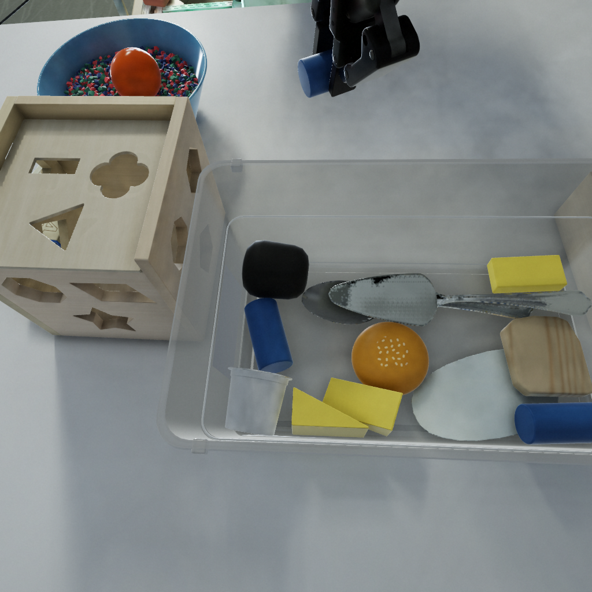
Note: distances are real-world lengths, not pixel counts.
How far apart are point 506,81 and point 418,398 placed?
399mm

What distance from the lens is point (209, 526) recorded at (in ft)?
1.067

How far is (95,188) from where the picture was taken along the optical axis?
30.3 cm

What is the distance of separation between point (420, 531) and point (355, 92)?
1.500 feet

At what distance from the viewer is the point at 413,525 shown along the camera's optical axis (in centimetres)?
31.9

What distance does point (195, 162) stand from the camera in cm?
35.6

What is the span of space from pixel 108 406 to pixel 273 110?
0.364 metres

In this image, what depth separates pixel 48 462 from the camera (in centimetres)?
35.1

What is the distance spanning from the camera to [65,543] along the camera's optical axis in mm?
325

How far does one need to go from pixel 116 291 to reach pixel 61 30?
1.603 ft

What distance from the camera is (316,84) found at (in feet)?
1.115

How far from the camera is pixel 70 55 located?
0.483 m

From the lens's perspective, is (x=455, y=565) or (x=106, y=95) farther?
(x=106, y=95)

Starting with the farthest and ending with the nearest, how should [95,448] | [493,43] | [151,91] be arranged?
[493,43]
[151,91]
[95,448]

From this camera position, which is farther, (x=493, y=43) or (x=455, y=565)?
(x=493, y=43)

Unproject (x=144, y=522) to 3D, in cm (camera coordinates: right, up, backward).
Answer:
(-11.4, -17.0, -32.8)

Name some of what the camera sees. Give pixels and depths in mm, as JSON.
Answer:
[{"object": "toy bun", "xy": [405, 366], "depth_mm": 344}, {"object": "yellow block", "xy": [522, 276], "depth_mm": 376}, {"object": "orange ball", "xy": [132, 76], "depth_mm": 429}, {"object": "blue bowl", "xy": [48, 79], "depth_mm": 463}, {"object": "cake server", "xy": [416, 292], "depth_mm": 375}, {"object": "blue cylinder", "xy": [260, 325], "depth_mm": 355}]

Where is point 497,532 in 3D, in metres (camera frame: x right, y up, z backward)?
(0.144, -0.169, -0.314)
